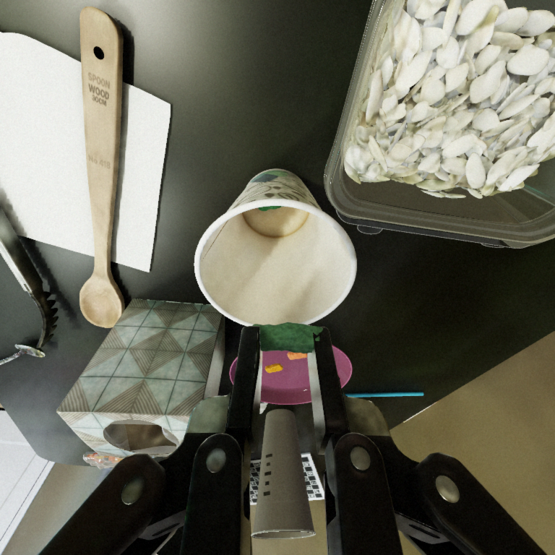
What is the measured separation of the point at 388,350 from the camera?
37.0 centimetres

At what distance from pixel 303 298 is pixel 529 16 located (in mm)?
201

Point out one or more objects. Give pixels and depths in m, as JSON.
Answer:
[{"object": "plastic cup", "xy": [274, 505], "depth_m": 0.359}, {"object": "pumpkin seeds", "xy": [483, 83], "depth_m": 0.147}, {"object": "paper cup", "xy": [287, 285], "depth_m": 0.185}]

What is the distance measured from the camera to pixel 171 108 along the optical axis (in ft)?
0.582

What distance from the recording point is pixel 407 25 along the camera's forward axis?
129mm

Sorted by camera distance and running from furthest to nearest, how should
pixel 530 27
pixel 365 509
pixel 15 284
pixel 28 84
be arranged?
1. pixel 15 284
2. pixel 28 84
3. pixel 530 27
4. pixel 365 509

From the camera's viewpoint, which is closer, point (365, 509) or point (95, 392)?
point (365, 509)

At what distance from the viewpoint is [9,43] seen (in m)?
0.152

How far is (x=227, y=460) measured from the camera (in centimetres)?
5.8

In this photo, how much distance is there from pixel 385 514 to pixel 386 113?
18.7 cm

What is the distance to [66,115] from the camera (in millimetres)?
176

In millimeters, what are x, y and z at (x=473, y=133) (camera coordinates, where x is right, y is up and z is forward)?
(142, 104, 173)

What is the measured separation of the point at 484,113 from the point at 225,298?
8.56 inches

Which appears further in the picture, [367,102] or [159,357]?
[159,357]

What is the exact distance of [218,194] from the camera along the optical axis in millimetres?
217

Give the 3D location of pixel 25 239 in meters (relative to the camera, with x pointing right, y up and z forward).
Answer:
(-0.255, 0.038, 0.242)

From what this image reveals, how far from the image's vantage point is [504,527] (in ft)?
0.162

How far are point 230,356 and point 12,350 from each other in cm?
32.1
